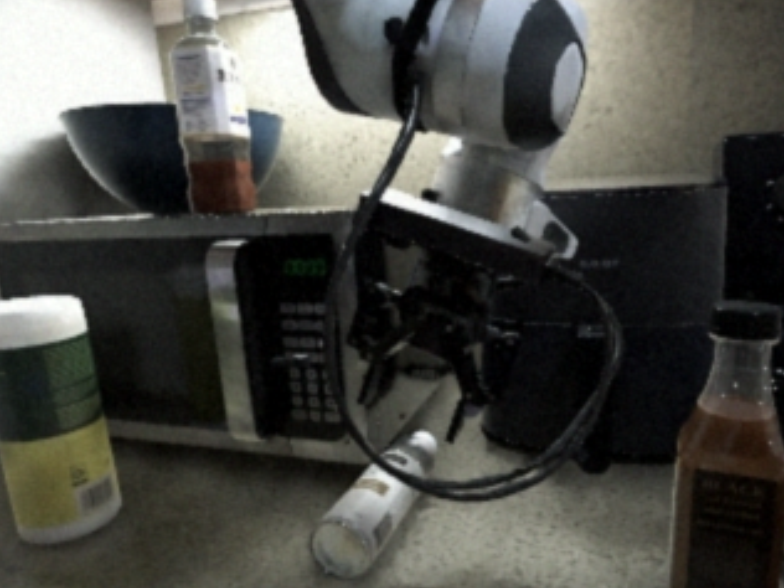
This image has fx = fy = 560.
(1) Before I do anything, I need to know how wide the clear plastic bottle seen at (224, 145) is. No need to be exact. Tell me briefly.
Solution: Somewhere near 0.07 m.
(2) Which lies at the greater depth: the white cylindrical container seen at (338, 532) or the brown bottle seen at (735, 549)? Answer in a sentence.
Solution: The white cylindrical container sits farther back.
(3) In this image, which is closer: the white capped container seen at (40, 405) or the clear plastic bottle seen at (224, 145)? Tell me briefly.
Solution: the white capped container
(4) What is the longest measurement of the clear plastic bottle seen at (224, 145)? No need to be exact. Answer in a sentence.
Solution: I'd put the clear plastic bottle seen at (224, 145) at 0.20 m.
